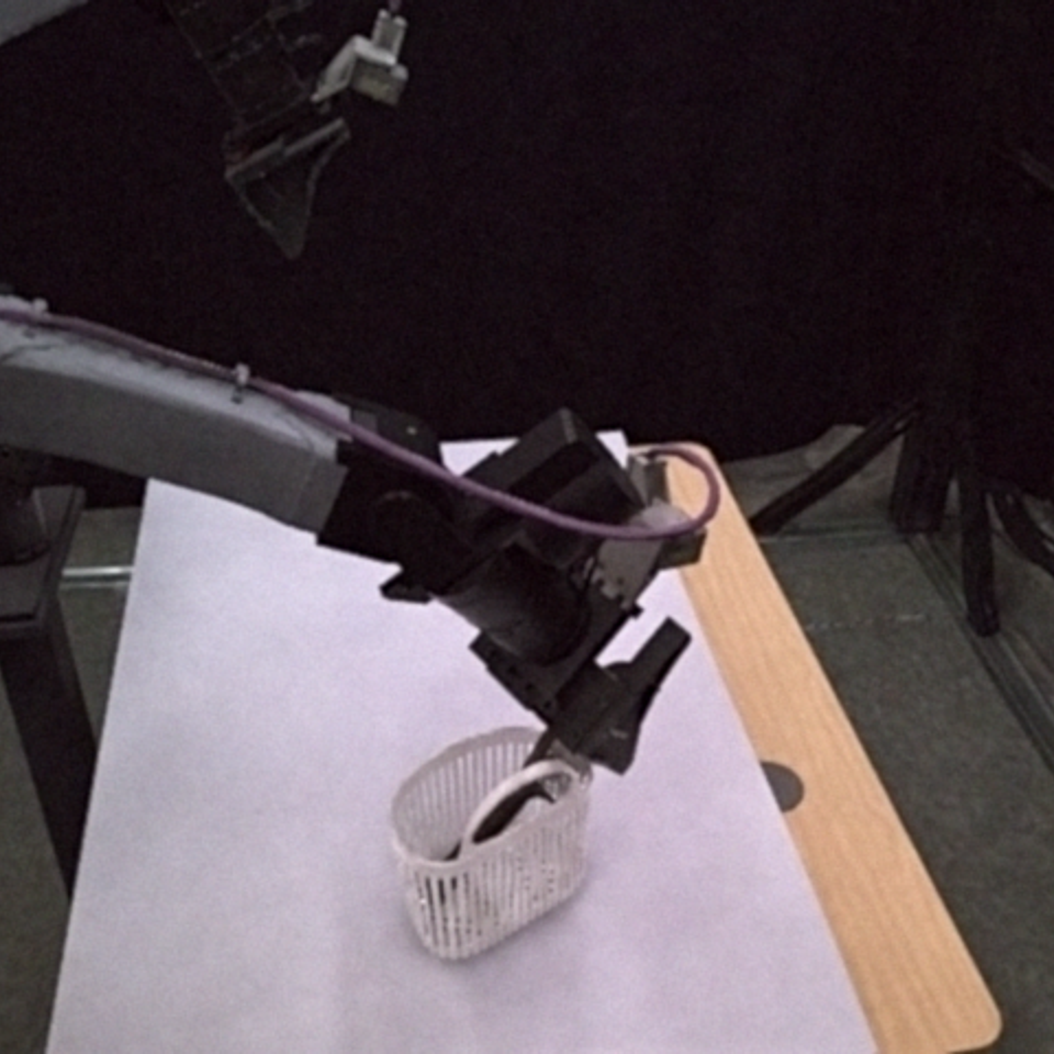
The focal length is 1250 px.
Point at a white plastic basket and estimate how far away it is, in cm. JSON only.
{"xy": [444, 943], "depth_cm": 80.5}
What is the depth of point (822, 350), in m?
2.39
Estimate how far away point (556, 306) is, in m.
2.15
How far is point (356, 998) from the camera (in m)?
0.79
